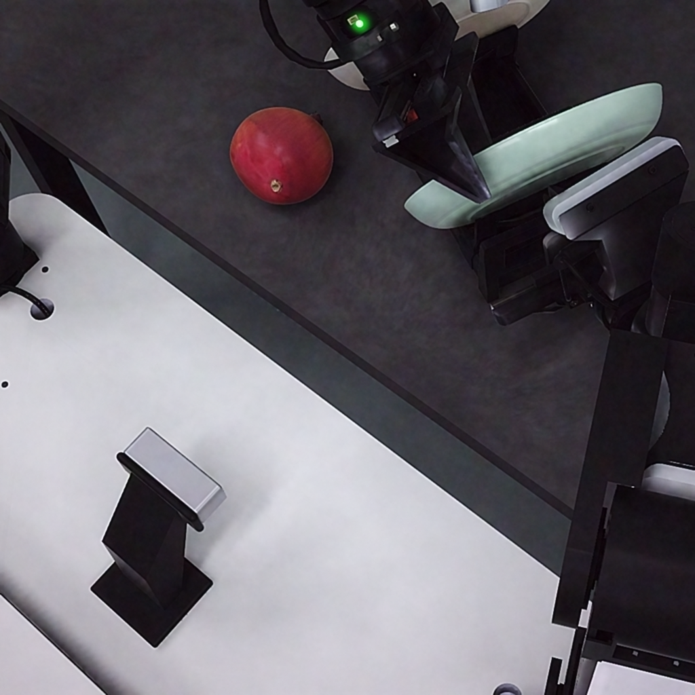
Operator: Taking depth into account, what's the distance between the fruit @ x=276, y=148 and the surface at x=685, y=153?
A. 7 in
B. 13 in
C. 37 in
D. 22 in
Robot: B
Operator: How far does the fruit @ x=276, y=148 lie from the point of view of this shot?
A. 85 in
B. 57 in
C. 38 in
D. 126 in
Robot: C
Operator: In this picture, how far from the camera is the surface at x=337, y=601?
A. 22 in
B. 35 in
Robot: B
Operator: Please compare the surface at x=70, y=666 and the surface at x=32, y=315 and say which is nearer to the camera.
A. the surface at x=32, y=315
B. the surface at x=70, y=666
Robot: B
Operator: Let me know the depth of the surface at x=685, y=153.
A. 25 in
B. 40 in
C. 16 in
Robot: B
Operator: Range to the surface at x=24, y=453?
A. 26 in
B. 56 in
C. 38 in
D. 83 in
Robot: C
Operator: What depth does the camera see the surface at x=515, y=330 at?
A. 10 in
B. 38 in
C. 19 in
Robot: B
Operator: Is the gap between the camera and the surface at x=193, y=104 smaller than 70 in?
A. No
B. Yes
Robot: B
